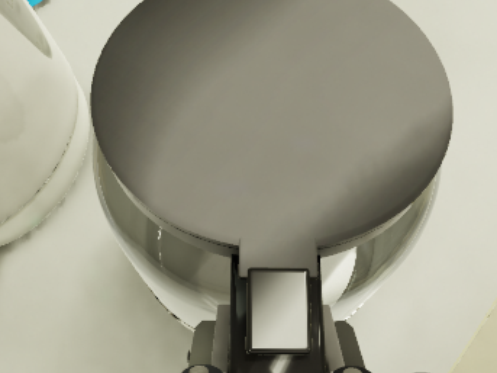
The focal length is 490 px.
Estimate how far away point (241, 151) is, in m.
0.139
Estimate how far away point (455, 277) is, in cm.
30.0
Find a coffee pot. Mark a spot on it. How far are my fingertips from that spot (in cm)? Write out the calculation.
Where the fingertips would meet: pixel (272, 332), depth ≈ 16.8 cm
Coffee pot: pixel (300, 100), depth ≈ 14.6 cm
Forward = object depth - fingertip depth = 14.6 - 16.8 = -2.2 cm
Right of the fingertips ≈ 0.8 cm
Down from the fingertips ≈ -7.4 cm
Distance = √(forward² + right² + down²) = √((-2.2)² + 0.8² + (-7.4)²) = 7.8 cm
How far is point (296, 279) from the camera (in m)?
0.128
